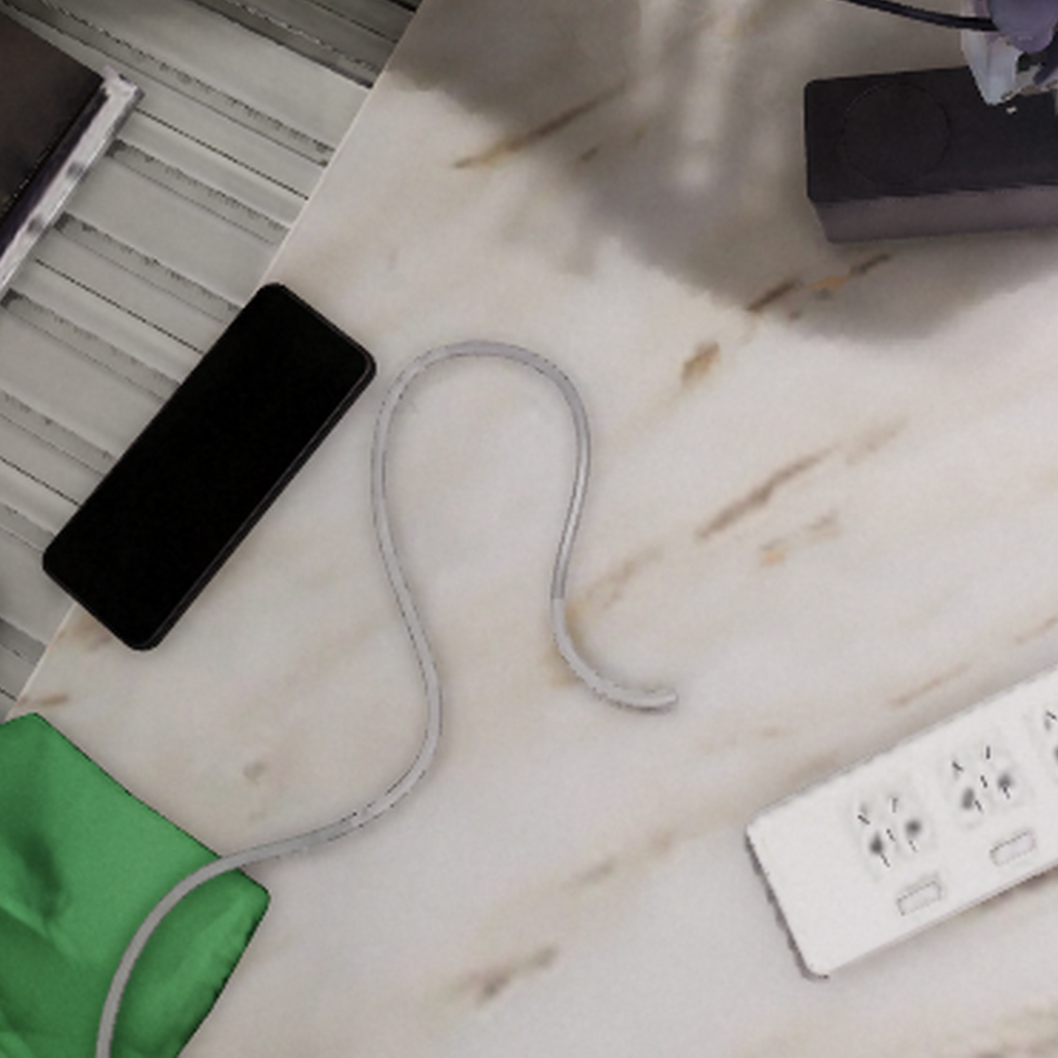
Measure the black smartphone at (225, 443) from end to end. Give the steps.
Physical size ≈ 17.2 cm
Opposite edges: (89, 612), (326, 319)
Size in the image = √((326 - 89)² + (612 - 319)²) = 377 px
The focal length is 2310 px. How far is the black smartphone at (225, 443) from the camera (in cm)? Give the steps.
Distance from the camera = focal length × physical size / size in the image = 2310 × 17.2 / 377 = 105.4 cm
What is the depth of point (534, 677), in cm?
101.9
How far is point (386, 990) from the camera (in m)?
0.99
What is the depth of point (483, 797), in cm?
100.7
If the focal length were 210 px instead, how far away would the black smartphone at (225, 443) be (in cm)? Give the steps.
Distance from the camera = focal length × physical size / size in the image = 210 × 17.2 / 377 = 9.6 cm
